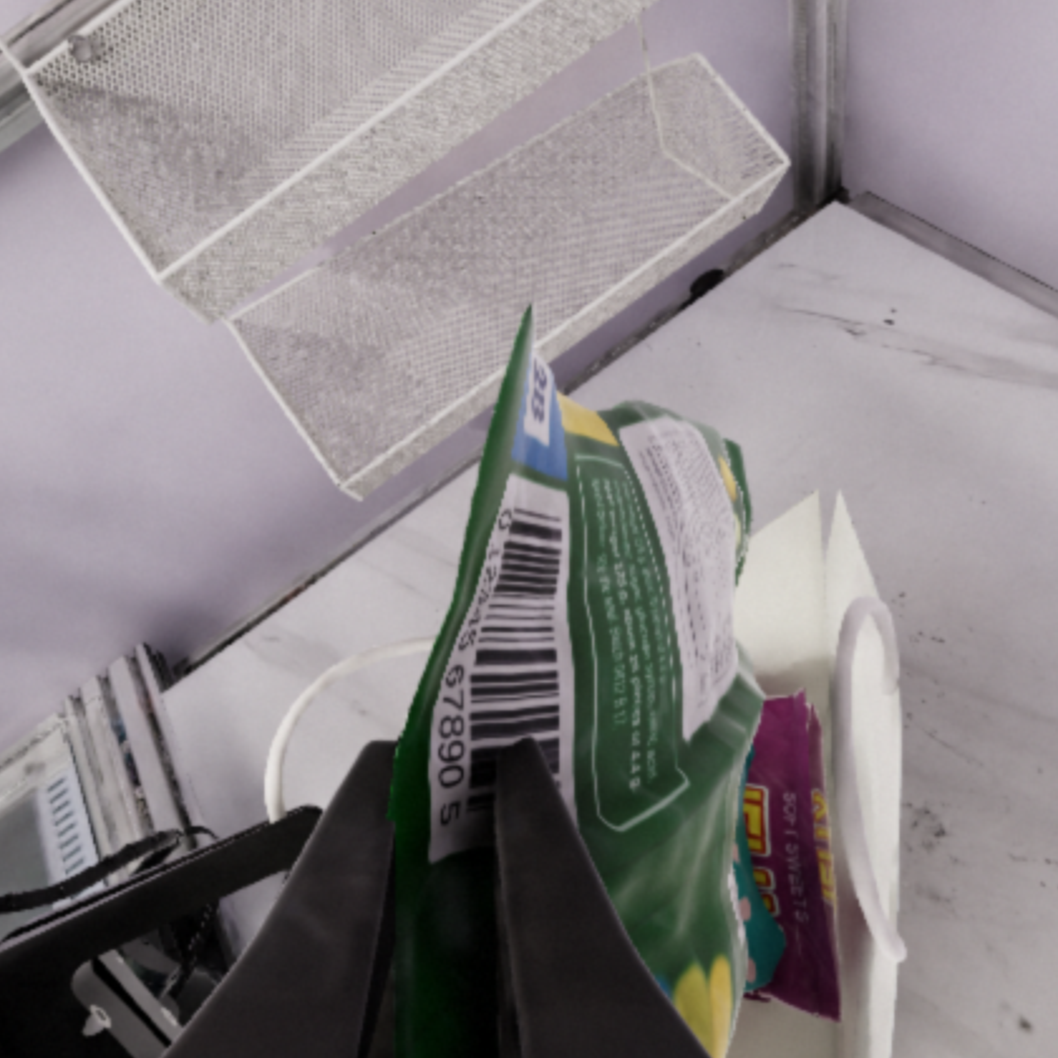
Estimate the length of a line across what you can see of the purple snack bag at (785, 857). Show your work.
Actual span ≈ 12.5 cm
Edge pixels: (777, 695), (793, 1009)
Span in the image = √((793 - 777)² + (1009 - 695)²) = 314 px
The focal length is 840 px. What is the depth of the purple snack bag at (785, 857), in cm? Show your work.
Depth = focal length × actual span / span in the image = 840 × 12.5 / 314 = 33.4 cm
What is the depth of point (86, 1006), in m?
0.17
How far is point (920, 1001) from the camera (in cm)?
42.3
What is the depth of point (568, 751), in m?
0.10
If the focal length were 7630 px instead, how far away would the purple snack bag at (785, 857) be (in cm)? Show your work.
Depth = focal length × actual span / span in the image = 7630 × 12.5 / 314 = 303.7 cm
